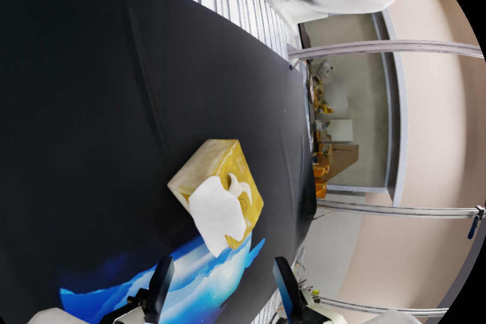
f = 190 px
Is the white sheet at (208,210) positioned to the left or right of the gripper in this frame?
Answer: From what I can see, left.
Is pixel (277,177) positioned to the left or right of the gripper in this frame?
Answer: From what I can see, right.
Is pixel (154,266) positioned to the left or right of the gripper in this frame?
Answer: From what I can see, left.
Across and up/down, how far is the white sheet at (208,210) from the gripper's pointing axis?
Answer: Move 1.5 centimeters left and 3.4 centimeters up.
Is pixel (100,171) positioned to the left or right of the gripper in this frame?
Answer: From what I can see, left.
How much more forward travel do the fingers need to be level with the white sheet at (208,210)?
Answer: Approx. 4.4 centimeters.
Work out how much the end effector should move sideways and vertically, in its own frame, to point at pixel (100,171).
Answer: Shift 11.1 centimeters left and 7.6 centimeters up.
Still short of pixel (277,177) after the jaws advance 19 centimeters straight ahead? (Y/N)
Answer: Y.
